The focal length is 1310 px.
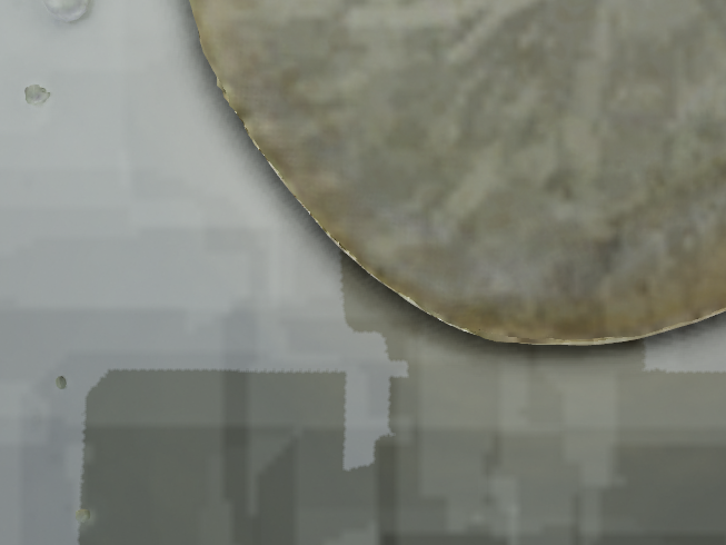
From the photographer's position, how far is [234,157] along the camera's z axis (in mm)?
156

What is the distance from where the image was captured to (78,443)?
0.156m

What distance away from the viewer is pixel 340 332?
0.153m

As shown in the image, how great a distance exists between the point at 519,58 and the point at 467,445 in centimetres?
4.4

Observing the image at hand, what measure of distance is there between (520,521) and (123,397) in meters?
0.049

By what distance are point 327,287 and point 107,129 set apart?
33 mm

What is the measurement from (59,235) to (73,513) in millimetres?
33

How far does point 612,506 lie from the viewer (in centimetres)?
14.7

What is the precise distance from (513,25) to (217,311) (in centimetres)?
4.8

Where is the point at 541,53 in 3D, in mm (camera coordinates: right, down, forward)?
(19, -23, 140)

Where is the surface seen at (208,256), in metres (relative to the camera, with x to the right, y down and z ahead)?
(-0.018, -0.002, 0.156)

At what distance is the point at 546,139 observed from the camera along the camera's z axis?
0.457ft

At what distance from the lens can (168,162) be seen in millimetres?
157

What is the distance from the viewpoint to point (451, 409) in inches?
5.92

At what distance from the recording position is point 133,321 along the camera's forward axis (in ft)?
0.513

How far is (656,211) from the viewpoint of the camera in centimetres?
13.7

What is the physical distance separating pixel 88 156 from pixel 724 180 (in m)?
0.074

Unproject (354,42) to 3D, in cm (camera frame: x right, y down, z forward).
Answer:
(-0.1, -2.5, 14.3)

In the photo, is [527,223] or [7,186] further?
[7,186]
